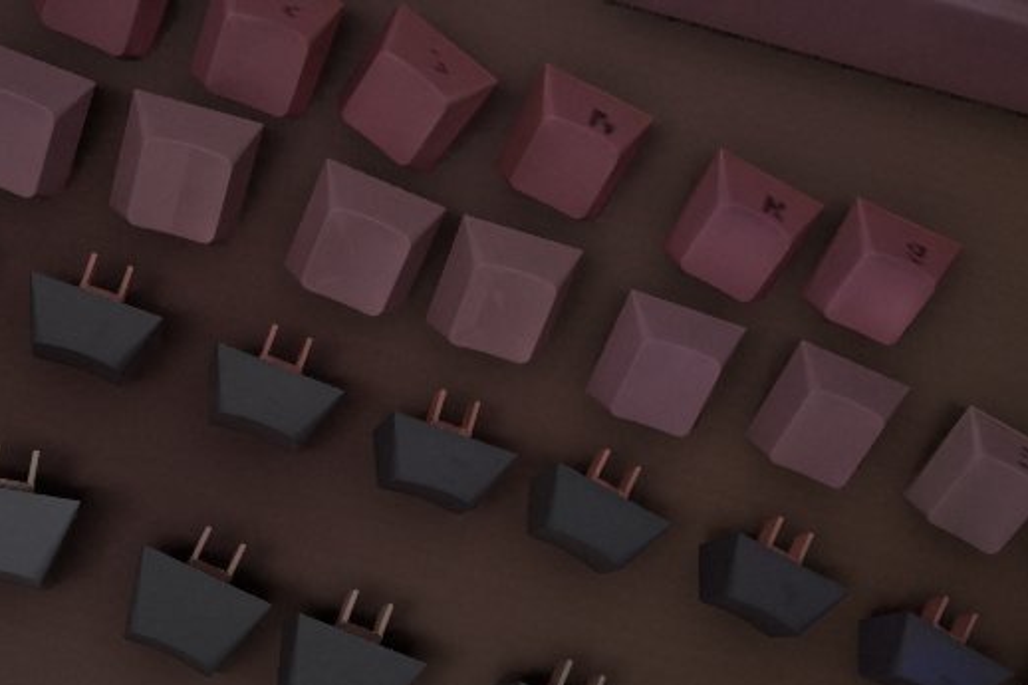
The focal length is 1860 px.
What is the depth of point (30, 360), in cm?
26.0
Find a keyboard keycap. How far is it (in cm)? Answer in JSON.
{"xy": [28, 128], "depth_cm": 25.4}
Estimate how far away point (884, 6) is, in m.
0.285
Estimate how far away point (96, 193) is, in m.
0.269
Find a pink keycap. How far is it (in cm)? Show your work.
Pixel: (419, 116)
Endpoints: (373, 144), (450, 41)
Apparent span = sqrt((450 - 373)**2 + (144 - 41)**2) = 129 px
True span ~ 1.9 cm
Depth = focal length * true span / apparent span = 1860 * 1.9 / 129 = 27.4 cm
